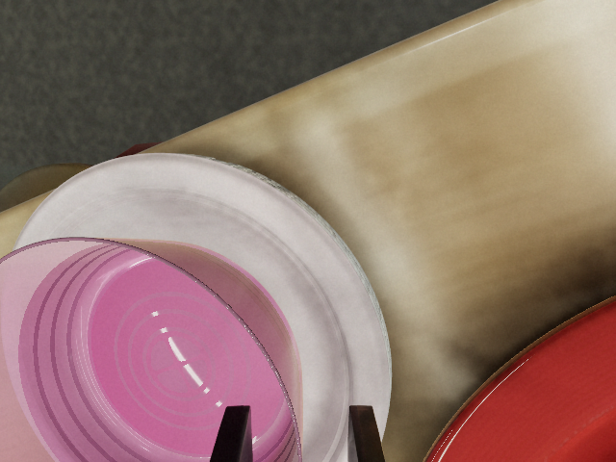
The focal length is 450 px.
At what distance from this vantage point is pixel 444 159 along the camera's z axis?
15.0 cm

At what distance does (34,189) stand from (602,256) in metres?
0.603

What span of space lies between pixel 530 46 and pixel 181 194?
0.391 feet

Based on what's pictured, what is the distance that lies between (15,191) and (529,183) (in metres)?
0.608

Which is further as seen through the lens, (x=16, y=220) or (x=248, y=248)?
(x=16, y=220)

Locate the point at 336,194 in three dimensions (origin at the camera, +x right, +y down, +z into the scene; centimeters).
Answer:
(1.0, -1.3, 16.0)

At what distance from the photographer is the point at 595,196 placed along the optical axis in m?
0.141

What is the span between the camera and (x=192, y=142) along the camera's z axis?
6.66 inches

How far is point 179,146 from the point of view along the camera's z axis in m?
0.171

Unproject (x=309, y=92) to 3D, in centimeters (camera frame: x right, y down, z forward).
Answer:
(0.1, -4.7, 15.6)

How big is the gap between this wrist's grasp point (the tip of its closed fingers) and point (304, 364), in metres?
0.033

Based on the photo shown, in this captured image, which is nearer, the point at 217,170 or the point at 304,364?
the point at 217,170

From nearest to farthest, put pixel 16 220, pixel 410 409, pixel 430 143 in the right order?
pixel 430 143, pixel 410 409, pixel 16 220

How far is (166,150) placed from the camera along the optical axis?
6.79 inches

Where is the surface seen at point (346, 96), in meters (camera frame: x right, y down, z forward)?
(0.013, -0.045, 0.153)

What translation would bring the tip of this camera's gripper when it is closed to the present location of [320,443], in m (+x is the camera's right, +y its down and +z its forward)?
(0.007, 0.017, 0.029)

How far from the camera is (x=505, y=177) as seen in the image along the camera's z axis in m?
0.146

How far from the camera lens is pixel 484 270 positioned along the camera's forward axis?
6.05 inches

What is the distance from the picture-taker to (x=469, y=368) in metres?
0.162

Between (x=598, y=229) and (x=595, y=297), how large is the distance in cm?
2.3

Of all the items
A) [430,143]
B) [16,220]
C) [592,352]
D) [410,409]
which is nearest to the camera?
[592,352]

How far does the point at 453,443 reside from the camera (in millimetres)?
140

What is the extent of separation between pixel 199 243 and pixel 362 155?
0.067 meters

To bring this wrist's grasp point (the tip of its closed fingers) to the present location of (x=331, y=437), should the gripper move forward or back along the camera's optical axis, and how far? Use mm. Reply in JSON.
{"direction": "forward", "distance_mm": 24}

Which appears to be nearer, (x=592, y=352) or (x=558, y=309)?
(x=592, y=352)

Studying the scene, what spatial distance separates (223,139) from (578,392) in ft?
0.464

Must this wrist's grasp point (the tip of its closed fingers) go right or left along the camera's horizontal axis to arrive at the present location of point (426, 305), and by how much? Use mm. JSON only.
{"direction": "right", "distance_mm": 45}
